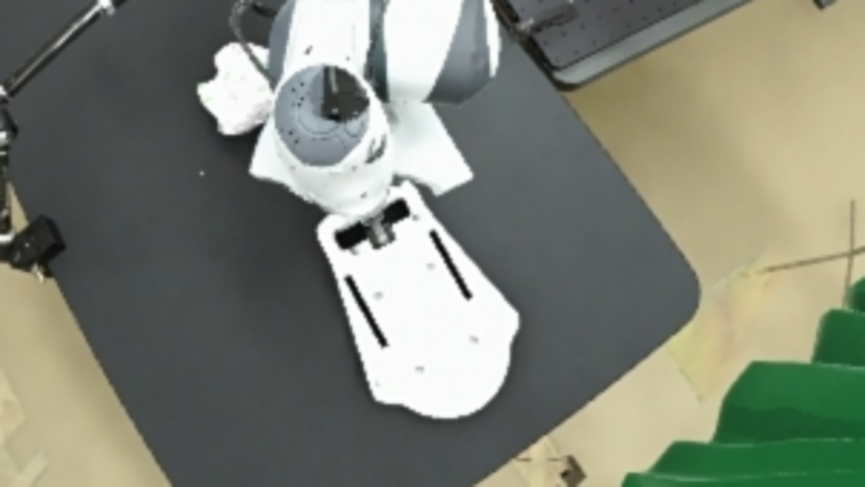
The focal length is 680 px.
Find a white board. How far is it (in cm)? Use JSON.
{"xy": [468, 365], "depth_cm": 76.8}
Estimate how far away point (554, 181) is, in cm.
83.5
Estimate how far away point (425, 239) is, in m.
0.789
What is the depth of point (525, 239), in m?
0.821
